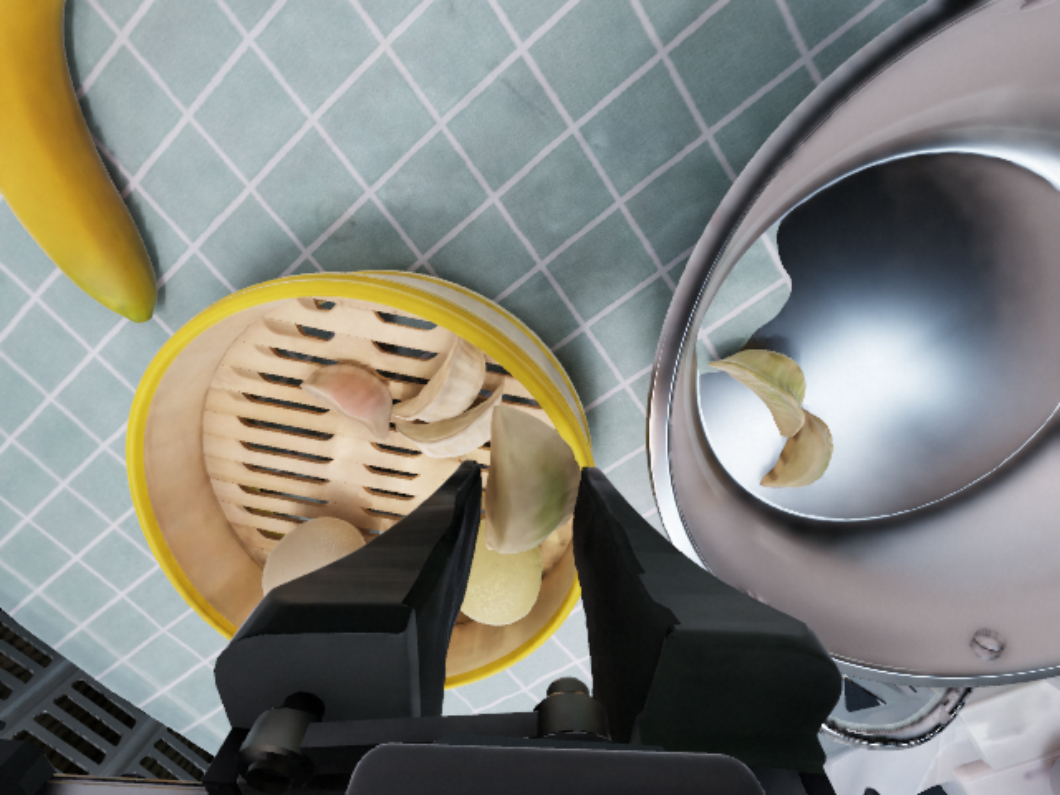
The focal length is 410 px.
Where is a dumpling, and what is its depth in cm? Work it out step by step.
Pixel: (532, 492)
Opposite edges: (528, 549), (538, 418)
Size in pixels = √((538 - 528)² + (549 - 418)²) = 131 px
Physical size ≈ 3.6 cm
Distance = focal length · physical size / size in pixels = 410 · 3.6 / 131 = 11.3 cm
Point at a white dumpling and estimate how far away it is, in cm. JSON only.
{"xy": [462, 426], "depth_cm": 18.7}
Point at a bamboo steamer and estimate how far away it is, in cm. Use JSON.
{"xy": [221, 353], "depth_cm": 20.1}
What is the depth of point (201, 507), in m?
0.222
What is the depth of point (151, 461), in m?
0.193
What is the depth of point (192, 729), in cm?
33.4
